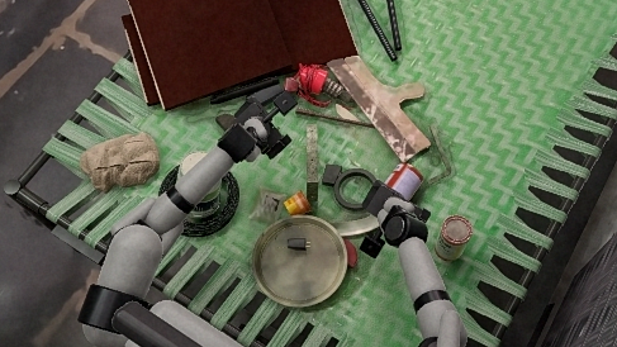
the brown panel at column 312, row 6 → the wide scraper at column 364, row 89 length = 1 foot
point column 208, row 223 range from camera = 5 feet
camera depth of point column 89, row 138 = 6 feet
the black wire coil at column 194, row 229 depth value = 5 feet
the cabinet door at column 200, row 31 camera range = 6 feet
